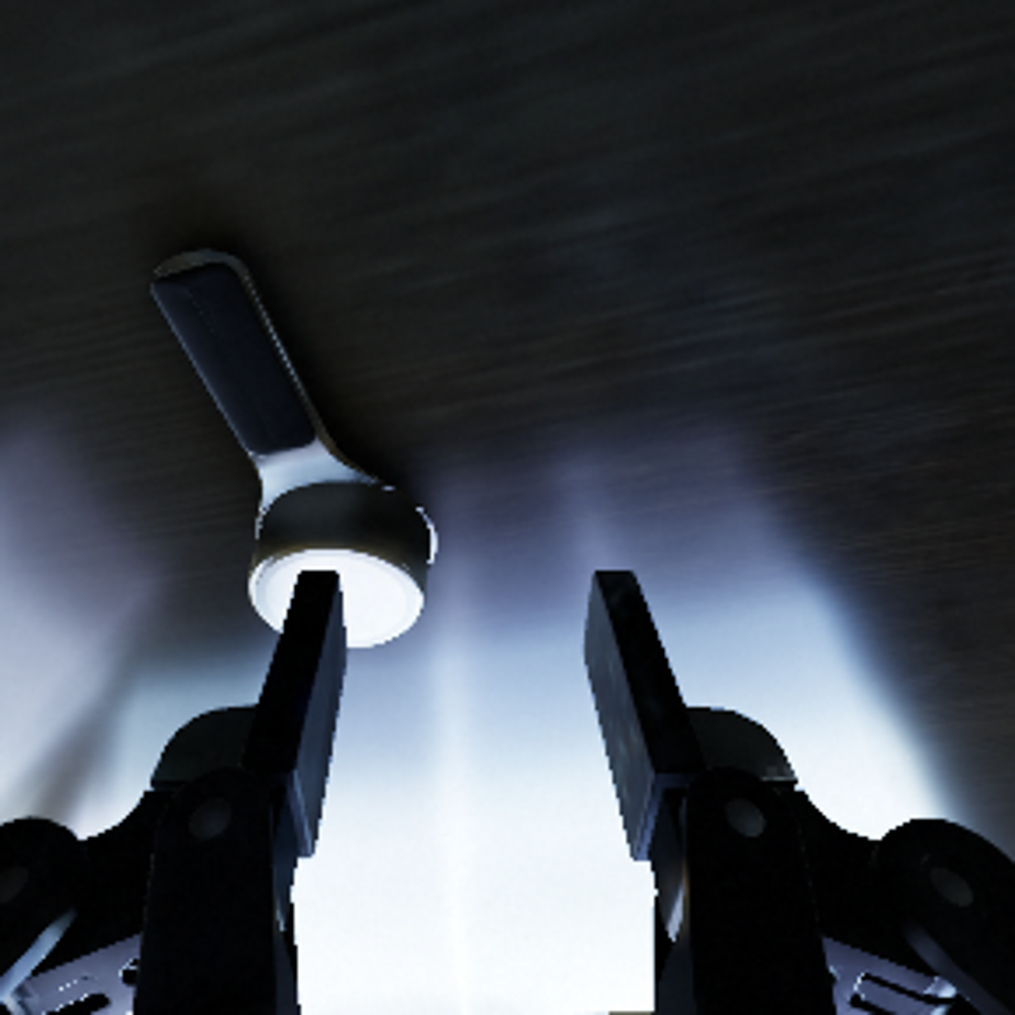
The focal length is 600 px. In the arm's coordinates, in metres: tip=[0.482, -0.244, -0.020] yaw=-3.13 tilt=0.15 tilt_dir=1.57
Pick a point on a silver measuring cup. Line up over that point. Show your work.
Silver measuring cup: pixel (225, 355)
Going straight down, the gripper lands at: (461, 401)
Gap right in the picture ≈ -0.059 m
Gap up in the picture ≈ 0.021 m
Picture right, in the arm's axes = (cos(yaw), sin(yaw)) = (cos(-3.13), sin(-3.13)) = (-1.000, -0.012)
Picture up, in the arm's axes = (-sin(yaw), cos(yaw)) = (0.012, -1.000)
Move = gap right × picture right + gap up × picture up = -0.059 × (-1.000, -0.012) + 0.021 × (0.012, -1.000) = (0.059, -0.020) m
Goal = tip + move = (0.482, -0.244) + (0.059, -0.020) = (0.541, -0.264) m
Distance to move = √(0.059² + (-0.020)²) = 0.062 m
Lined up already (within 0.02 m)? 0.062 ≥ 0.02, so no
